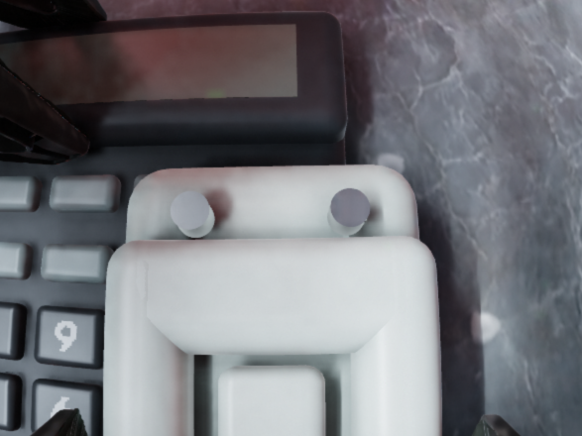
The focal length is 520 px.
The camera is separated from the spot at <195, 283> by 83 millimetres.
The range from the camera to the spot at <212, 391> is 90 millimetres.
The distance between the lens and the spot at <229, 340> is 82 millimetres.
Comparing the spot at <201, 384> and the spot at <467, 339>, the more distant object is the spot at <467, 339>.
